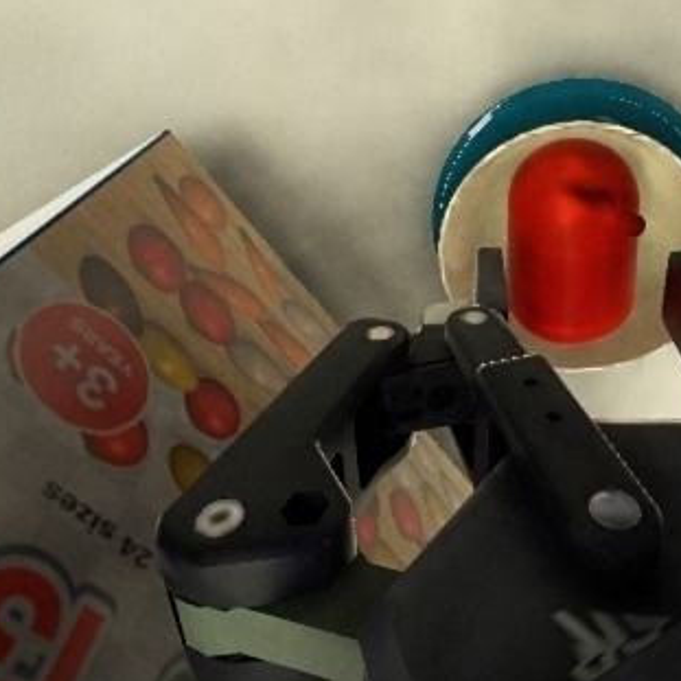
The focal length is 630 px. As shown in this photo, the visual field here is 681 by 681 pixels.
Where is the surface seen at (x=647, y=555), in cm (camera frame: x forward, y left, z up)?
(6.8, -3.5, -2.4)

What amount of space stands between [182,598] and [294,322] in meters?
0.12

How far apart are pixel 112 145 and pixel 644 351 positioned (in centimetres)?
18.9

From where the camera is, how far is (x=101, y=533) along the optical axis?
12.4 centimetres

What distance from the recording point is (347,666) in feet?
0.27

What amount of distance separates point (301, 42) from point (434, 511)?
0.537 feet

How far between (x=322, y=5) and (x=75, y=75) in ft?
0.27

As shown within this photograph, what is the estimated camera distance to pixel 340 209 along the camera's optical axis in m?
0.23

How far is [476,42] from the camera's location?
187mm

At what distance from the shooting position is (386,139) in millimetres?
210

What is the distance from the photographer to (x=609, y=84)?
17.2 centimetres

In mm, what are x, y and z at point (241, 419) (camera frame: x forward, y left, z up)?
(166, 19, -17)

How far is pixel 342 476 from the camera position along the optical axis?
0.11 meters

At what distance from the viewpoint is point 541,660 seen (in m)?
0.07

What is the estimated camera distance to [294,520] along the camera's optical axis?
0.09 m

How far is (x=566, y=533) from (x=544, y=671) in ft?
0.05

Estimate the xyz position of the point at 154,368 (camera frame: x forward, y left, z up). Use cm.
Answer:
(15.1, 3.5, -0.4)
